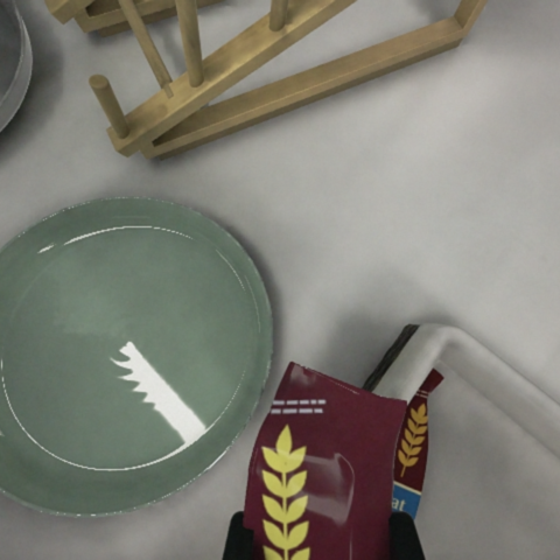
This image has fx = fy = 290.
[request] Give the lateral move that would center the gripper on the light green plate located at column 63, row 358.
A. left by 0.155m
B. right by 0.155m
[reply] A
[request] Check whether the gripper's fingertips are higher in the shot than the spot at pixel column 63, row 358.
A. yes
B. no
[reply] B
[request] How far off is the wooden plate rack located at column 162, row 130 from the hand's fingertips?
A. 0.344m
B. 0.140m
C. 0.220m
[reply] C
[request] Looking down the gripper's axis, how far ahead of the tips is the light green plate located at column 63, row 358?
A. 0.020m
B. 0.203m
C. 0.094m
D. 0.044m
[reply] C
